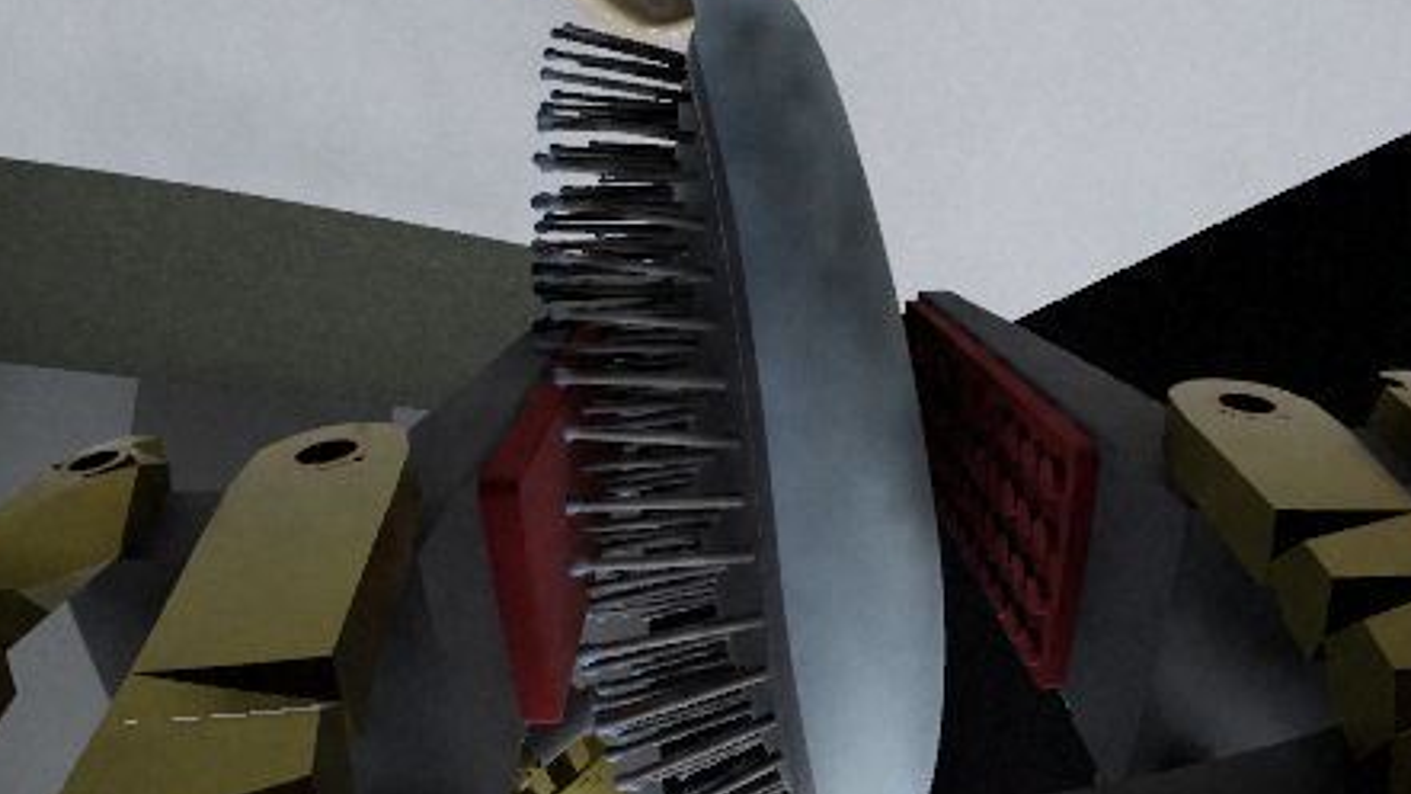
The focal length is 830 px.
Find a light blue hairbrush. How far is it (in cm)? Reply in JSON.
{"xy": [839, 721], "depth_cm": 6.6}
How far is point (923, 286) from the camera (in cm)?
56.9
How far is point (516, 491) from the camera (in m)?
0.055
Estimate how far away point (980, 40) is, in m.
0.328
